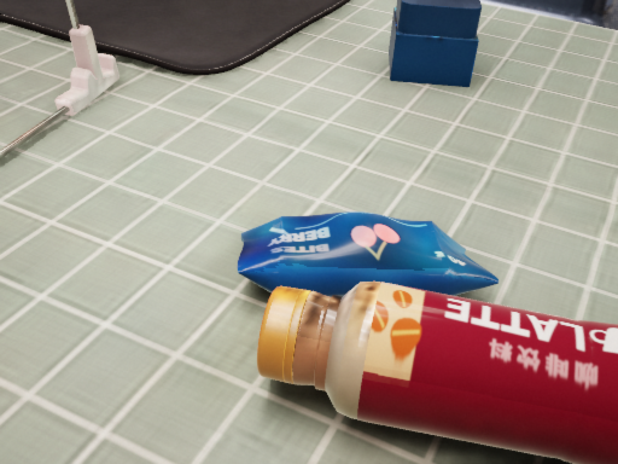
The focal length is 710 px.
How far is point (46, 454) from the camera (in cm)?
26.9
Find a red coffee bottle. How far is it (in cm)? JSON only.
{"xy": [543, 402], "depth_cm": 24.8}
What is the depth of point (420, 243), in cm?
34.8
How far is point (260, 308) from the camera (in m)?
0.34
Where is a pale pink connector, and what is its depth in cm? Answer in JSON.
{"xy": [94, 64], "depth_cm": 49.8}
